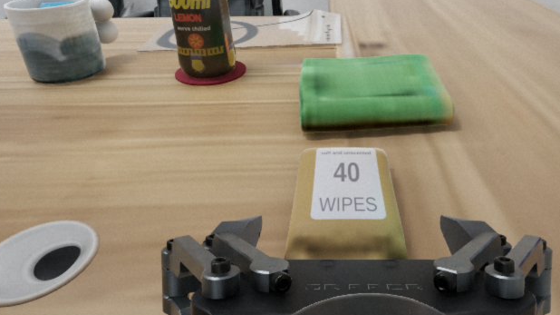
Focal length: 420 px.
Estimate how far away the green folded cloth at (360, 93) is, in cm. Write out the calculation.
Actual span ≈ 15.3 cm
Endpoints: (299, 96), (445, 89)
Apparent span = sqrt((445 - 299)^2 + (96 - 89)^2) = 146 px
Distance = focal length * actual span / apparent span = 420 * 15.3 / 146 = 44.0 cm
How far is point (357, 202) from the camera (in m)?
0.27
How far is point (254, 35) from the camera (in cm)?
69.9
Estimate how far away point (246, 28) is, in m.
0.73
